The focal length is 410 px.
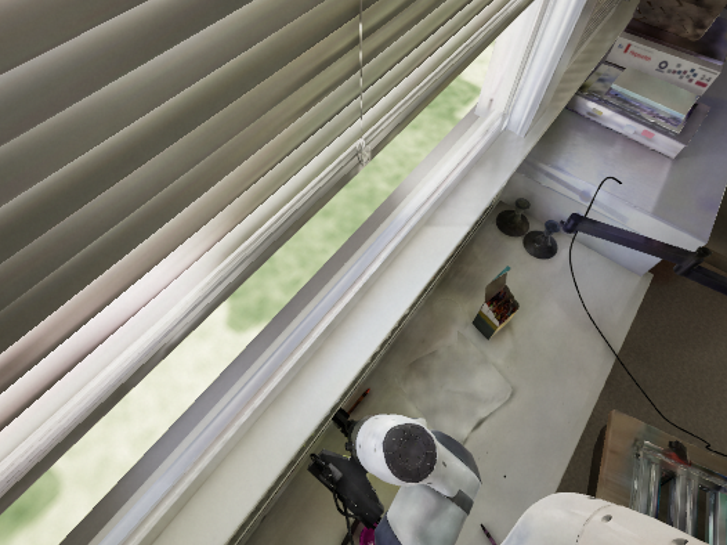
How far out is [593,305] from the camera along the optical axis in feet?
3.432

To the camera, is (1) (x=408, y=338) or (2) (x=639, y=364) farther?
(2) (x=639, y=364)

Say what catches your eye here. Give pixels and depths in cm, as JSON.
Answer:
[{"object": "thick book", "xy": [604, 118], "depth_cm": 104.7}, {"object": "white napkin", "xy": [452, 375], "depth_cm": 95.8}, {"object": "dark round stand", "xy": [542, 245], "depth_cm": 110.7}]

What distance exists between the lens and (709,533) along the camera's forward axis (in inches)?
32.85

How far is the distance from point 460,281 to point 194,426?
27.87 inches

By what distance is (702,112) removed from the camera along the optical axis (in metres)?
1.020

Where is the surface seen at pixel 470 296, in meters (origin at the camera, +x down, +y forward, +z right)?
(0.061, 1.059, 0.281)

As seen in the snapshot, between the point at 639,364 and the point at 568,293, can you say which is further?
the point at 639,364

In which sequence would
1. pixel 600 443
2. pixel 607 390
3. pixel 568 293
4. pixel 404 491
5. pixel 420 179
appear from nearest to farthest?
pixel 404 491 < pixel 420 179 < pixel 600 443 < pixel 568 293 < pixel 607 390

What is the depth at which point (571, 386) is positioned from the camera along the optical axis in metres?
0.947

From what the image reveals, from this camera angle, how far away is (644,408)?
1758 millimetres

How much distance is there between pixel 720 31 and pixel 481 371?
112.6cm

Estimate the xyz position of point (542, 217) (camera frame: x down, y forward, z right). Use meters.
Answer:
(-0.157, 1.159, 0.516)

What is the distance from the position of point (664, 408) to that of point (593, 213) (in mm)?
1236

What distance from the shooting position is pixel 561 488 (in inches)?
63.64

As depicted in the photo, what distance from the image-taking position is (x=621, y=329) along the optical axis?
1.013 meters

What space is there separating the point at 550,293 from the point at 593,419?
100.3 centimetres

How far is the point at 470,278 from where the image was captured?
1.084 m
